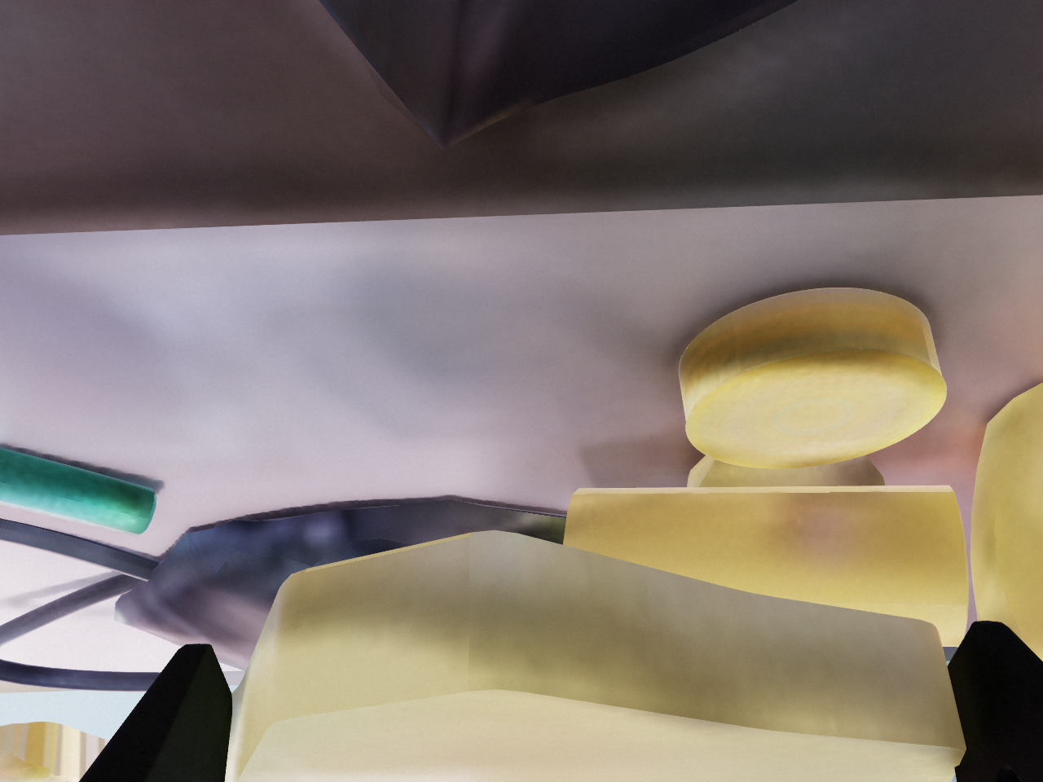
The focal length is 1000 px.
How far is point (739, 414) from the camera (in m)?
0.218
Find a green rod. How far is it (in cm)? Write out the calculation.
Location: (111, 511)
Opposite edges: (67, 520), (80, 468)
Size in pixels = √((80 − 67)² + (520 − 468)²) = 54 px
Physical size ≈ 1.4 cm
Depth = focal length × physical size ÷ size in pixels = 1000 × 1.4 ÷ 54 = 25.9 cm
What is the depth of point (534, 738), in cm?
9.9
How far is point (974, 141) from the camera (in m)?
0.126
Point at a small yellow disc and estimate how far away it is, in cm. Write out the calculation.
Location: (812, 401)
Opposite edges: (682, 399), (937, 356)
Size in pixels = √((937 − 682)² + (399 − 356)²) = 259 px
Physical size ≈ 5.3 cm
Depth = focal length × physical size ÷ size in pixels = 1000 × 5.3 ÷ 259 = 20.5 cm
